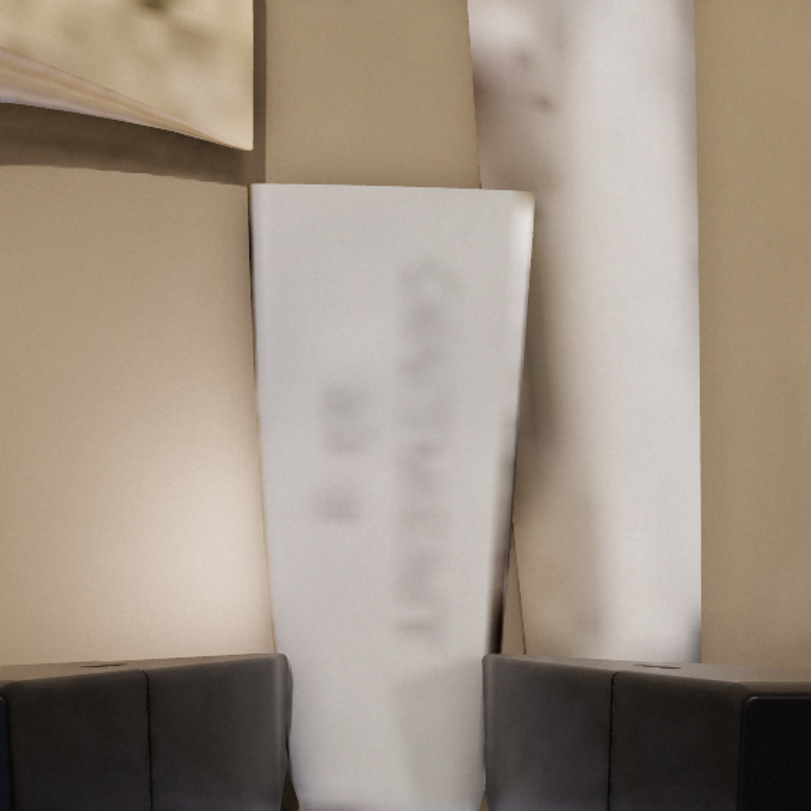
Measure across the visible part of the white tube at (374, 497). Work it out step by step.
True size ~ 3.0 cm
Edge pixels: (260, 497), (513, 497)
Size in pixels = 513 - 260 = 253 px
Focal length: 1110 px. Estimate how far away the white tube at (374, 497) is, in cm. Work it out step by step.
Distance from the camera = focal length * true size / size in pixels = 1110 * 3.0 / 253 = 13.2 cm
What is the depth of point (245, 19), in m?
0.140
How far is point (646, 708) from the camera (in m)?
0.069
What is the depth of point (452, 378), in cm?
13.5
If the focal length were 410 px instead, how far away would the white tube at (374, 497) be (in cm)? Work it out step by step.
Distance from the camera = focal length * true size / size in pixels = 410 * 3.0 / 253 = 4.9 cm
